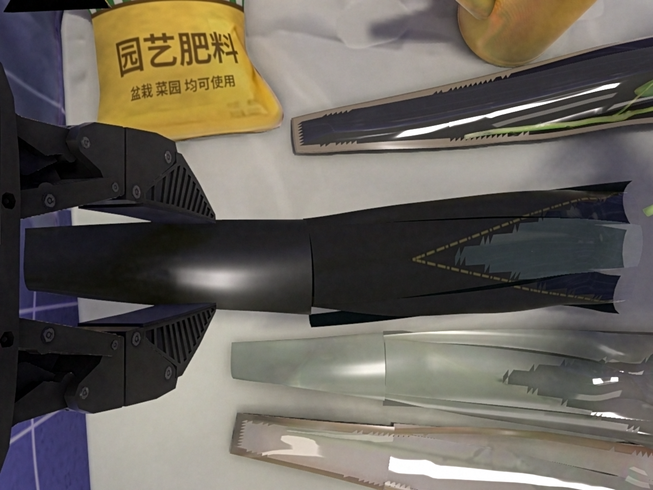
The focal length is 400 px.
camera-to-pixel [499, 7] distance: 32.0 centimetres.
measured depth of the translucent bouquet sleeve at [572, 387]: 35.6 centimetres.
farther item, pixel [106, 195] vs pixel [536, 60]: Pixel [536, 60].
